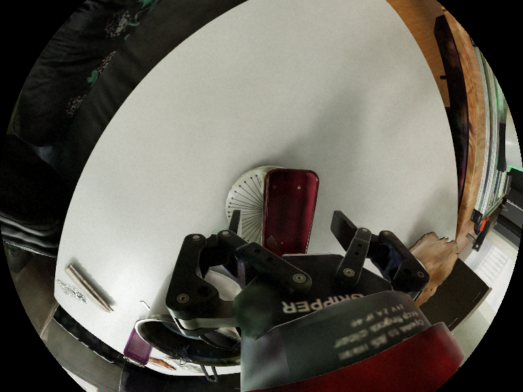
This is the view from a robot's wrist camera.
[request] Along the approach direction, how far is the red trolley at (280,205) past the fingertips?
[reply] 8 millimetres
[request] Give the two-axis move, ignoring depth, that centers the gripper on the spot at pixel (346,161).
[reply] Right by 81 millimetres, up by 46 millimetres
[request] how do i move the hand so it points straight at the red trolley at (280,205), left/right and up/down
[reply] Left by 5 millimetres, up by 5 millimetres
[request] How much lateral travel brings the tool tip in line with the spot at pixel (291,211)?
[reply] Right by 6 millimetres
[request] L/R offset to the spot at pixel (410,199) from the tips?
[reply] Right by 222 millimetres
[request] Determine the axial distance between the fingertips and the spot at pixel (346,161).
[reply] 42 millimetres
